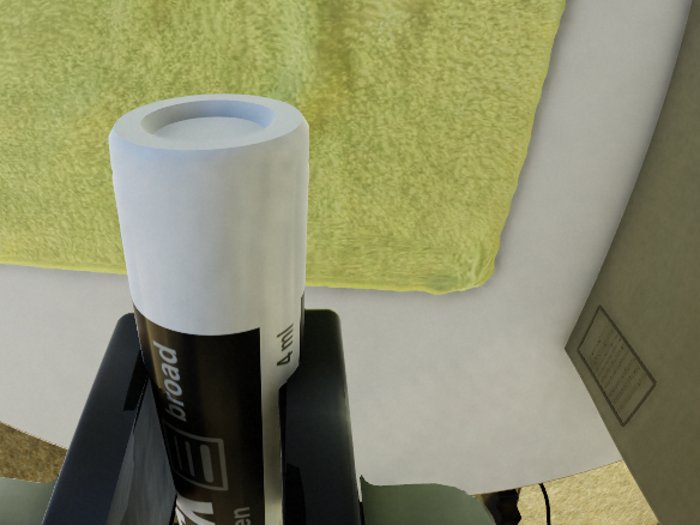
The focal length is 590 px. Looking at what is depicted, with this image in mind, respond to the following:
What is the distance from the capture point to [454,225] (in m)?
0.314

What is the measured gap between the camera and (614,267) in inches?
13.22

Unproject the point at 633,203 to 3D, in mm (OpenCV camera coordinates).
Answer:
(167, -33, 321)

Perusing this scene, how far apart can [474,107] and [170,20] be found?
0.149 m

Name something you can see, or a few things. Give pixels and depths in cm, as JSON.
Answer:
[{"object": "black whiteboard marker", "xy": [201, 320], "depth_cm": 5.2}]

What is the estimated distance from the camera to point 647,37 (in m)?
0.276

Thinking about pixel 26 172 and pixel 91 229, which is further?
pixel 91 229

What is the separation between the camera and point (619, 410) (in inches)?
12.30

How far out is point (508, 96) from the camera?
0.280 meters

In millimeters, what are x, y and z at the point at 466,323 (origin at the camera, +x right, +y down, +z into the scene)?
(72, 37, 356)

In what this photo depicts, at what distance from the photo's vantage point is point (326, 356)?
0.212 ft

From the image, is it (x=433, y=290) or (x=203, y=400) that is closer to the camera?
(x=203, y=400)

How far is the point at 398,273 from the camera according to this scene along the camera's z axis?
1.064 feet

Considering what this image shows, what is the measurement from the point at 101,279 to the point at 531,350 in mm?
271

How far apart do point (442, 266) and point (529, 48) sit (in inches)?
4.95

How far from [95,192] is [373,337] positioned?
179 mm

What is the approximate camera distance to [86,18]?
229mm
